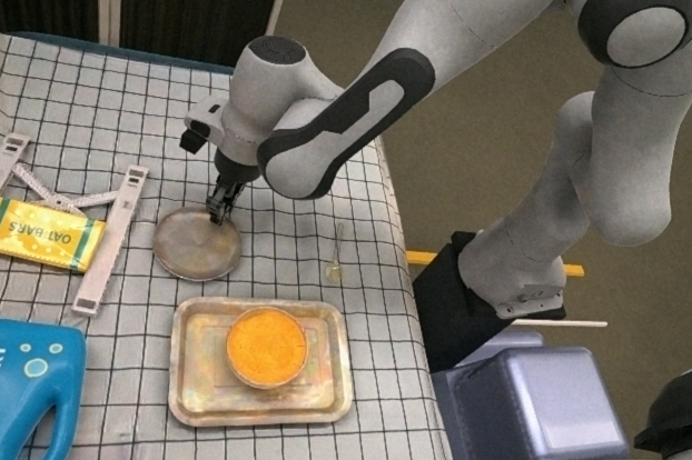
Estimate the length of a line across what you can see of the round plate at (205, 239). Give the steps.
Actual span ≈ 13.8 cm
Edges: (152, 243), (242, 243)
Span in pixels = 242 - 152 = 90 px
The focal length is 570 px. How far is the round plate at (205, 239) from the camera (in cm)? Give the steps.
Distance from the camera = focal length * actual span / span in pixels = 570 * 13.8 / 90 = 87.4 cm
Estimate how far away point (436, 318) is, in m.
1.11
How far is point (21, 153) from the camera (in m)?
0.89
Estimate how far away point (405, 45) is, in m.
0.59
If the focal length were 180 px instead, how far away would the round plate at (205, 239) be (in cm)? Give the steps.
Distance from the camera = focal length * actual span / span in pixels = 180 * 13.8 / 90 = 27.6 cm
